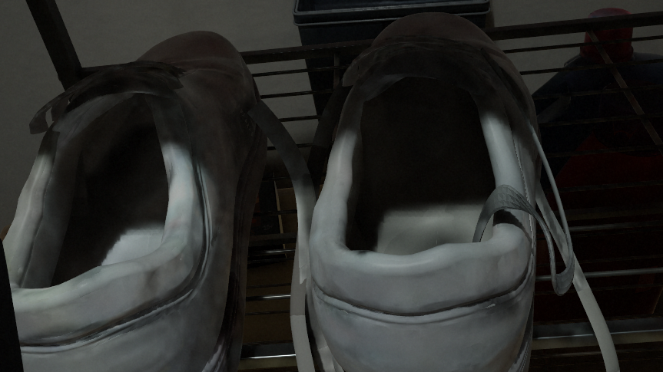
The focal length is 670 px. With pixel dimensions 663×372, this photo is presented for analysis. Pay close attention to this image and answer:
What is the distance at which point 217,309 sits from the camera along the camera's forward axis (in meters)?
0.259

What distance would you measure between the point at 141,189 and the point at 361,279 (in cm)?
19.0

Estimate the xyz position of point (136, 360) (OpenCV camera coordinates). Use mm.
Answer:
(-65, 58, 223)

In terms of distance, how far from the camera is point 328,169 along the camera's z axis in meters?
0.257

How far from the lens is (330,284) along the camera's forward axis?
0.213 metres

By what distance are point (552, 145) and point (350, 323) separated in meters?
0.627

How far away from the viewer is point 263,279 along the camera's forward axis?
2.983ft

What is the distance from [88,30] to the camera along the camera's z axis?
2.983 ft

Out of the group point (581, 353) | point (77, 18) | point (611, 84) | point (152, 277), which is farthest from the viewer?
point (77, 18)

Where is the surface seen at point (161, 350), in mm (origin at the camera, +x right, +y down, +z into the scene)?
(-58, 56, 227)

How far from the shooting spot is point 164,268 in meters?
0.223

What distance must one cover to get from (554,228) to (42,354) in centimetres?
20.8

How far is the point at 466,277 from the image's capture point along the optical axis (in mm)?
197

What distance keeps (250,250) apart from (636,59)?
536 millimetres

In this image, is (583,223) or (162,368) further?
(583,223)

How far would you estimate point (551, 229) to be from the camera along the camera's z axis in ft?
0.948

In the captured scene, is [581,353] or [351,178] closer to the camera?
[351,178]

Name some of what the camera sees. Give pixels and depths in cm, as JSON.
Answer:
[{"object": "metal shoe rack", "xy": [641, 20], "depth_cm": 49.1}, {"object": "white sneaker", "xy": [502, 196], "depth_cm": 21.7}]
